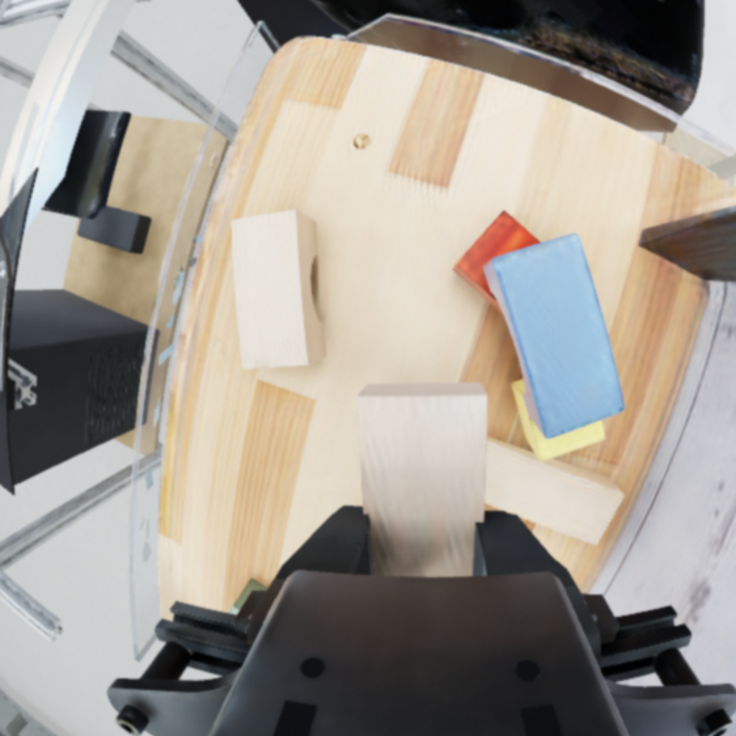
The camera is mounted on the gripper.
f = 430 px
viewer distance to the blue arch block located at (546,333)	128 mm
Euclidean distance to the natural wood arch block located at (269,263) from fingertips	117 mm
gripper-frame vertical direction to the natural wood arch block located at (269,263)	up
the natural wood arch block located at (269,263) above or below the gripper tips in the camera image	above
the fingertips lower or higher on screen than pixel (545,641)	higher
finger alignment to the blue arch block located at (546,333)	37 mm to the right; 53 mm up
